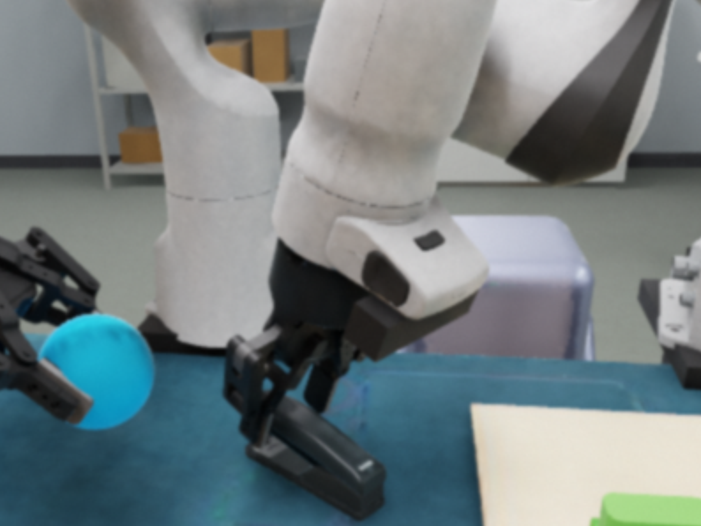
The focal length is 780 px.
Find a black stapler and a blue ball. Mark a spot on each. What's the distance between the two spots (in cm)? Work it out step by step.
Black stapler: pixel (299, 433), depth ≈ 54.7 cm
Blue ball: pixel (99, 350), depth ≈ 43.1 cm
Difference in the image plane ≈ 13.0 cm
Depth difference = 54.7 − 43.1 = 11.6 cm
Distance = √(difference in the image plane² + depth difference²) = √(13.0² + 11.6²) = 17.4 cm
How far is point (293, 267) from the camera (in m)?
0.467
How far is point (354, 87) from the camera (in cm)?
38.5
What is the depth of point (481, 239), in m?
0.953
